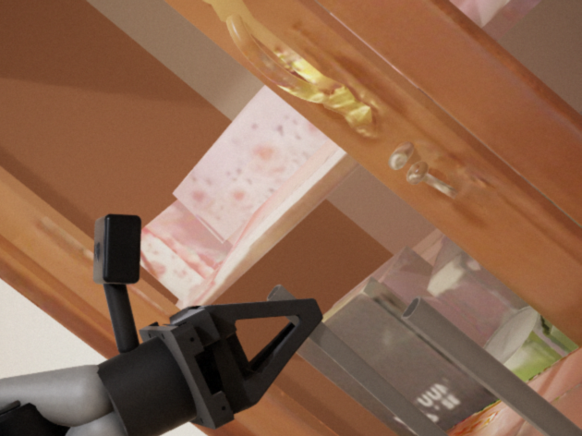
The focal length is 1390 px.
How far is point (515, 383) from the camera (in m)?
0.636
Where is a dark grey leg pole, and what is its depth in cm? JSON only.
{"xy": [554, 422], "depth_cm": 63.8}
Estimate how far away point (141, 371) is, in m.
0.834
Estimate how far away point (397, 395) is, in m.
0.894
